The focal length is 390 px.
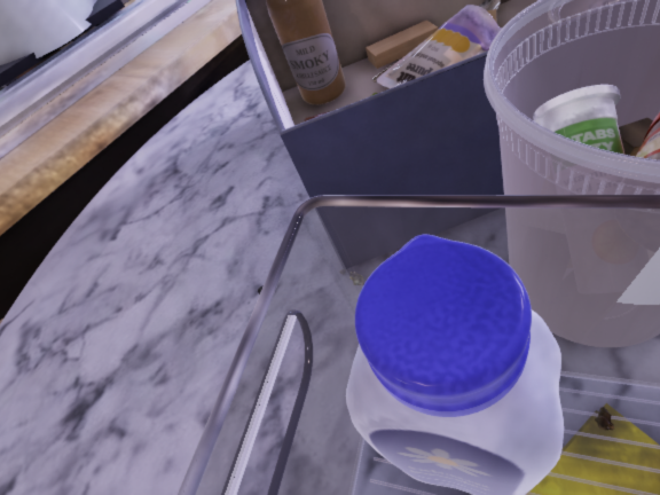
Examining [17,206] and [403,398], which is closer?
[403,398]

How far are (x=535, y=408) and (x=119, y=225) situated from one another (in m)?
0.389

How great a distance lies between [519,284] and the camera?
0.081 metres

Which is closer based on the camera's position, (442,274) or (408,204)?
(442,274)

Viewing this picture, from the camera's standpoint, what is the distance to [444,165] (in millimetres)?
219

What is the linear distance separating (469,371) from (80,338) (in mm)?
322

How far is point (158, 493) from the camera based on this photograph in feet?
0.727

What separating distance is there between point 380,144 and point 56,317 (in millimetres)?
299

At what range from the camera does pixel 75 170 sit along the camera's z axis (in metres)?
0.422

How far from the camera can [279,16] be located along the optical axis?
1.118 feet

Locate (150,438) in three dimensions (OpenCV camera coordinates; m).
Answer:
(-0.106, 0.114, 0.243)

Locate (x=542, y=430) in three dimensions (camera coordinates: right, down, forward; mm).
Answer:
(51, 44, 89)

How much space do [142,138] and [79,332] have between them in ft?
0.856

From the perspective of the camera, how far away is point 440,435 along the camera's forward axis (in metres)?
0.098

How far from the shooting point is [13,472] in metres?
0.258

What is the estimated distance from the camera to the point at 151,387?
26.4cm

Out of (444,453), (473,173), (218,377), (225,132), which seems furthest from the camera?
(225,132)
